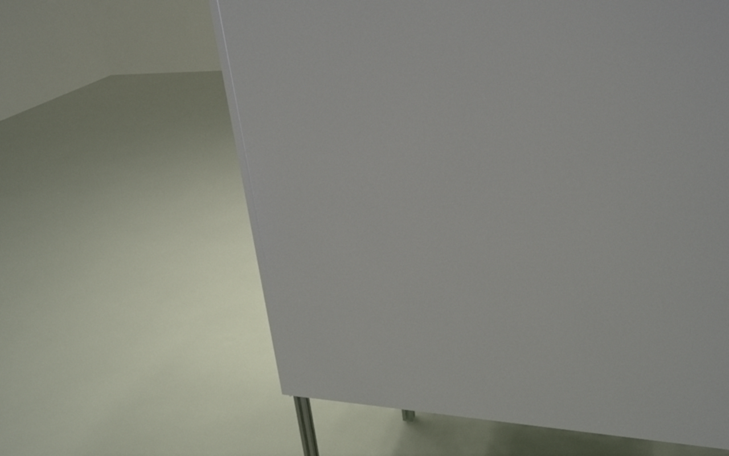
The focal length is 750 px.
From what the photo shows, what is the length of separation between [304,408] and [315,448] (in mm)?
145

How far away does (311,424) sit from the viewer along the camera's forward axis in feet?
6.384

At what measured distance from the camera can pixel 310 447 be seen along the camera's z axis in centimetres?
194.9

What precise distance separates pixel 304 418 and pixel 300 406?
0.034 m

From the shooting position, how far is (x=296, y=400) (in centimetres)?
189.4

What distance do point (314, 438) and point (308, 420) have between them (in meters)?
0.071

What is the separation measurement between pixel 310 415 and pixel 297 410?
0.133ft

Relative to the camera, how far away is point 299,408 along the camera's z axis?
6.274 feet

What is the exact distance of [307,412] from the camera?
191.0cm

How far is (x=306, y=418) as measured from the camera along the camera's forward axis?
6.264 ft

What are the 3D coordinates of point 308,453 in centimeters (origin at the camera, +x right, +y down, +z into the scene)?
(-14.7, 59.2, 197.2)

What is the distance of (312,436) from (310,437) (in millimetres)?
28

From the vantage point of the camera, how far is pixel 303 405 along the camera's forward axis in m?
1.894

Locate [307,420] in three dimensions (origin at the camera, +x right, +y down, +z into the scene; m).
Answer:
(-0.144, 0.491, 1.913)

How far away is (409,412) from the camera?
279.4cm

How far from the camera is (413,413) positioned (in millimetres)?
2829

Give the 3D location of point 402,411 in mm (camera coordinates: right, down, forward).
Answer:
(143, 685, 2801)

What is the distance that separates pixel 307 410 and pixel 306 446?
4.77 inches
